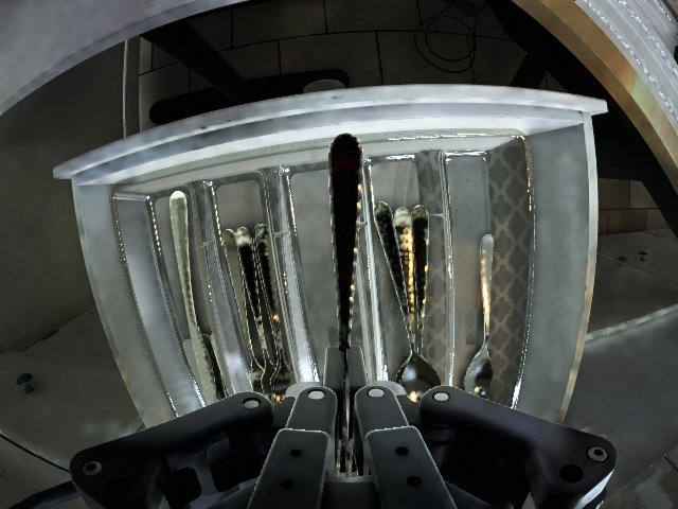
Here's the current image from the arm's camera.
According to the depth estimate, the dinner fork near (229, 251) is 0.254 m from the camera.
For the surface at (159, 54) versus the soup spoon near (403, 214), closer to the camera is the soup spoon near (403, 214).
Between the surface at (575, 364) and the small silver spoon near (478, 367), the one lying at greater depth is the small silver spoon near (478, 367).
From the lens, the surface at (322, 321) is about 0.270 m away.
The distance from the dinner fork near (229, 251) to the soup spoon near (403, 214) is 0.147 m.
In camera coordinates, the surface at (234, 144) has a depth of 0.177 m.
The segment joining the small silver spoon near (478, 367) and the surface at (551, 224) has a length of 0.154 m.
